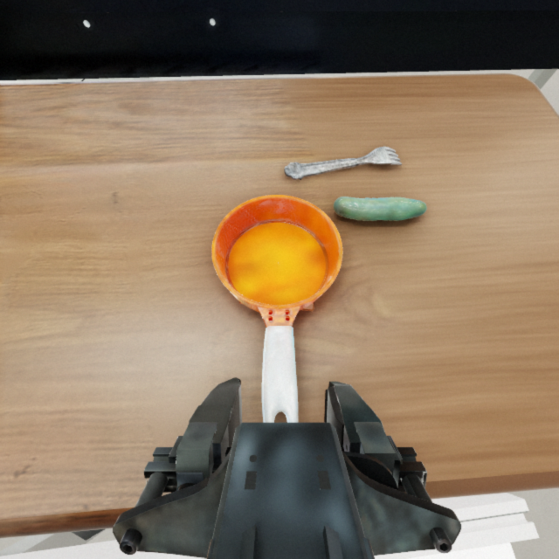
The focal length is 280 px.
sensor-to-green cucumber near 376,210 distance: 22.4 cm.
the spot at 79,178 depth (from camera): 25.2 cm.
the orange pot near 277,272 depth value: 21.4 cm.
the spot at 465,187 z-depth: 25.7 cm.
far object the grey fork near 384,155 vs the spot at 96,373: The grey fork near 384,155.
measured depth of the spot at 332,136: 28.1 cm.
the spot at 395,308 vs the spot at 308,100 nearer: The spot at 395,308.
